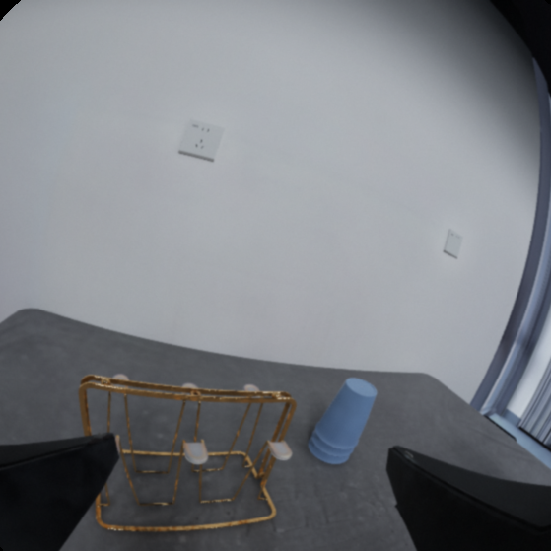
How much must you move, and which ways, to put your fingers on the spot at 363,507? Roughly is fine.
Right 13 cm; down 27 cm; forward 25 cm
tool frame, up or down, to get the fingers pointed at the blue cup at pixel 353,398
Down
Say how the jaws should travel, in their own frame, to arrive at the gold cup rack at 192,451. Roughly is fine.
Left 7 cm; down 8 cm; forward 13 cm
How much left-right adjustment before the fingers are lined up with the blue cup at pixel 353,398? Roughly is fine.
Right 12 cm
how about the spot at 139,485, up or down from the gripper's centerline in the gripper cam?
Down
